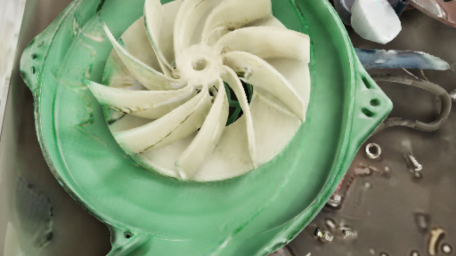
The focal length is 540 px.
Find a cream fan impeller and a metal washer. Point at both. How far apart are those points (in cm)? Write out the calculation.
Cream fan impeller: at (149, 112), depth ≈ 32.6 cm
Metal washer: at (367, 152), depth ≈ 35.4 cm
Difference across the image ≈ 14.0 cm
Depth difference = 35.4 − 32.6 = 2.8 cm
Straight-line distance = √(difference across the image² + depth difference²) = √(14.0² + 2.8²) = 14.3 cm
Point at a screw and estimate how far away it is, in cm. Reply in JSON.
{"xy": [318, 230], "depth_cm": 33.2}
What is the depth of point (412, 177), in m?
0.353
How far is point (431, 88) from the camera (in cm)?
35.4
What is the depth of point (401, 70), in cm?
38.0
